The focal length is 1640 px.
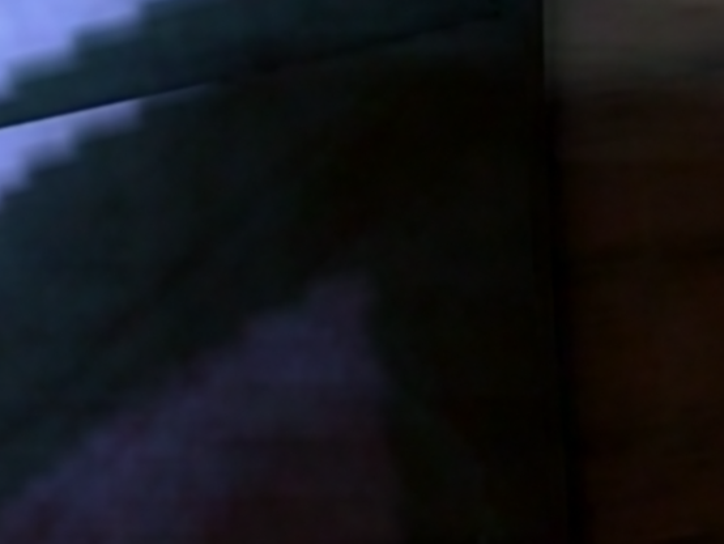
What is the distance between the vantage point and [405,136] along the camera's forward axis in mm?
90

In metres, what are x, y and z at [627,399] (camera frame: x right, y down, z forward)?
(0.016, 0.008, 0.097)

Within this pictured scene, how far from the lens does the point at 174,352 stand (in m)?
0.092

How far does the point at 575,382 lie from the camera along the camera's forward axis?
0.317ft

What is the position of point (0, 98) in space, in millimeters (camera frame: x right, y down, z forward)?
(-20, -10, 91)

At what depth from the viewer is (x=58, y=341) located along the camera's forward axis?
3.63 inches

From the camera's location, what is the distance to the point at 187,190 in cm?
9.1

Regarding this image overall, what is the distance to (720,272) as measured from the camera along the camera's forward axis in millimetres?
95

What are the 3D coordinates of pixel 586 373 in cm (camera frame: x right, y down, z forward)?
(1.3, 0.6, 9.7)

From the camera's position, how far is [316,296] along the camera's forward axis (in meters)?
0.091

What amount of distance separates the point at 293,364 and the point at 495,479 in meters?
0.013

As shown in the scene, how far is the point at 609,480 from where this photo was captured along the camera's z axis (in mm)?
97

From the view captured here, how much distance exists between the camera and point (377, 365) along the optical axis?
0.091 m
